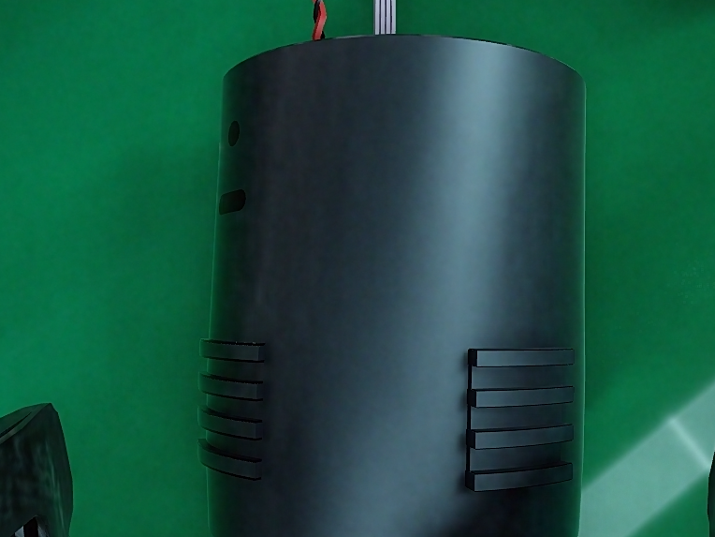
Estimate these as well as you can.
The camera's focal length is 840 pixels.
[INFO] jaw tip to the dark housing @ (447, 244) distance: 27 millimetres
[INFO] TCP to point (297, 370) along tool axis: 12 millimetres
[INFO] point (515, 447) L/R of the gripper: Right
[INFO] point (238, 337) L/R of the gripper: Left
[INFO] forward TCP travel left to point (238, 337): 20 millimetres
